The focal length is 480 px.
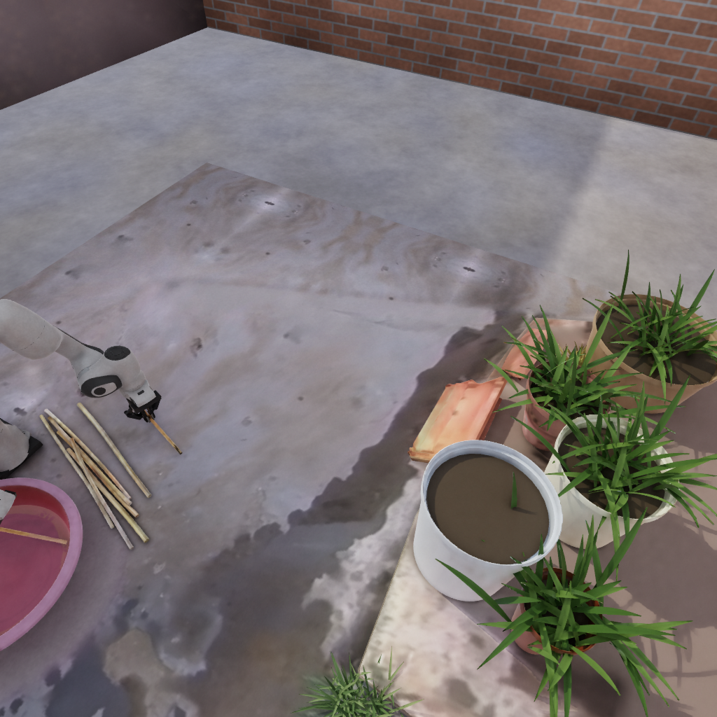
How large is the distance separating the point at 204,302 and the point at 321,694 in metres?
1.568

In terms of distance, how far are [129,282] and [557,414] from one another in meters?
1.905

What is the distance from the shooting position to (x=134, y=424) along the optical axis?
5.687ft

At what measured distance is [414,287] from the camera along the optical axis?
7.481ft

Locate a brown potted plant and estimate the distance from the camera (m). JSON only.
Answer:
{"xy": [539, 619], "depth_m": 1.042}

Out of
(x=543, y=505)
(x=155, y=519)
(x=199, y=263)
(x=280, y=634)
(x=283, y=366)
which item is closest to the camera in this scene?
(x=543, y=505)

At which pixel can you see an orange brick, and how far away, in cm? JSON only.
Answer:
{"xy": [458, 418], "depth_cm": 170.3}

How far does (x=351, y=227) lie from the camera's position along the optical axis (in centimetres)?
258.2

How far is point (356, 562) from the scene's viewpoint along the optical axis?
1448mm

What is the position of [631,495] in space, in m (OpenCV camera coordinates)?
(0.733, 0.368, 1.296)

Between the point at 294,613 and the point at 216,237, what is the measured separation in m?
1.833

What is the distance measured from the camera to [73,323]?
2046mm

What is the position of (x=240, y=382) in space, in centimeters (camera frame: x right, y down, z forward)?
(-45.9, 9.4, 187.4)

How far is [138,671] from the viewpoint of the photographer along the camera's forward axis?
4.102 ft

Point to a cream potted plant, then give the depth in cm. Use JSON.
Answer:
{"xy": [615, 461], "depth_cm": 132.9}

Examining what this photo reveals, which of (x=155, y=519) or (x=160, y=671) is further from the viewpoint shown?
(x=155, y=519)

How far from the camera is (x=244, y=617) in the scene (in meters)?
1.341

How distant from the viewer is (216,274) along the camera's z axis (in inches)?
90.20

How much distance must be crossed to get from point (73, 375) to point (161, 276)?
62.9 centimetres

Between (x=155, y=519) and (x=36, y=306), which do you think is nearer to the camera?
(x=155, y=519)
